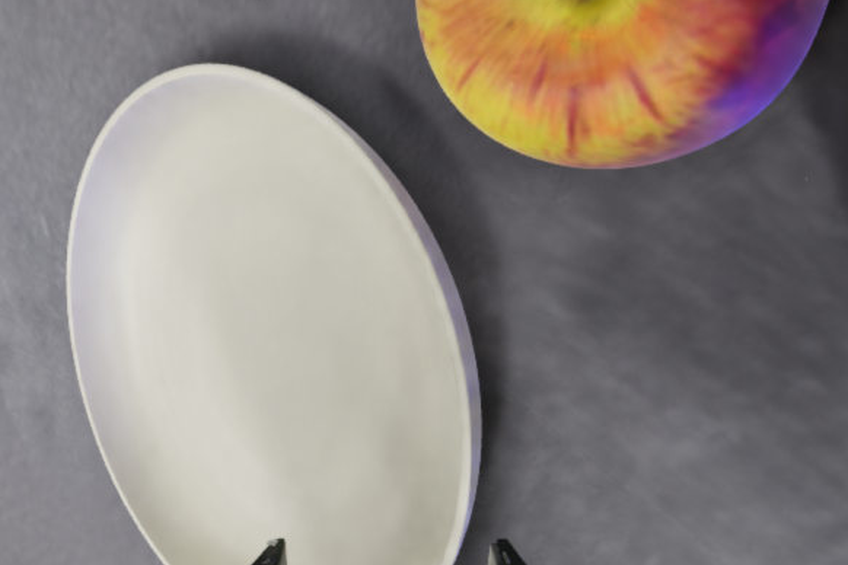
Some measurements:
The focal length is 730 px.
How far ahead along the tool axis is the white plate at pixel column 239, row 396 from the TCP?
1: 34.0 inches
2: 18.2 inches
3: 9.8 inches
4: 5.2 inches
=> 4
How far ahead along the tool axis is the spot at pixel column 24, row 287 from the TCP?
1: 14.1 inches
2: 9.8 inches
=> 2
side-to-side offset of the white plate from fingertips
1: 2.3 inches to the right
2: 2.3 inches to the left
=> 2
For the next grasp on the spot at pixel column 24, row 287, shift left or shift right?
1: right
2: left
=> 2
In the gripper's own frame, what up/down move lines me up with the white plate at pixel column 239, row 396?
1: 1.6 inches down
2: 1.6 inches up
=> 1
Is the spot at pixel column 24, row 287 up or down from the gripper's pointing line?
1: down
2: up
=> 1
